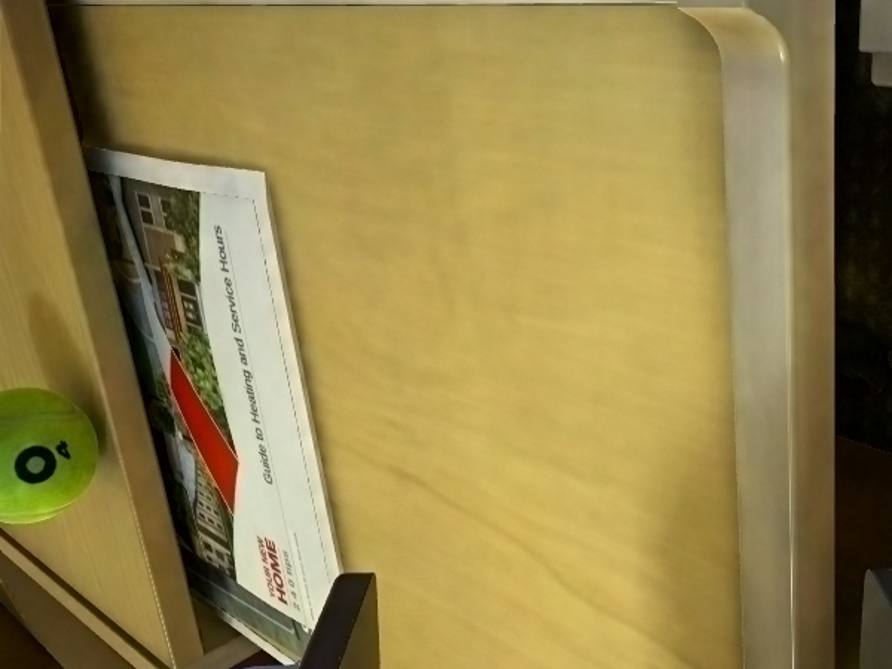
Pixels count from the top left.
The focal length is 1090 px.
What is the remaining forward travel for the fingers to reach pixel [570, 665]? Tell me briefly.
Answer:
6.4 inches more.
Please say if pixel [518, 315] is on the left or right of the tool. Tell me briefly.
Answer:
My answer: left.
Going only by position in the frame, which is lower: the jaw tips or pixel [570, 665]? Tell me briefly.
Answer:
Pixel [570, 665] is lower in the frame.
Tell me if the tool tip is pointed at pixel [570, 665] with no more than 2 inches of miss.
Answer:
No.
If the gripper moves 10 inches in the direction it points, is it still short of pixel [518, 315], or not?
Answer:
No.
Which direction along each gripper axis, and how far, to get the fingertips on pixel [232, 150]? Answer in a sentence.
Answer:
Go 5.8 inches to the left, 2.6 inches up and 10.1 inches forward.
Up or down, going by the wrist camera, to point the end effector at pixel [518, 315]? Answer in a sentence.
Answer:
The gripper should go up.
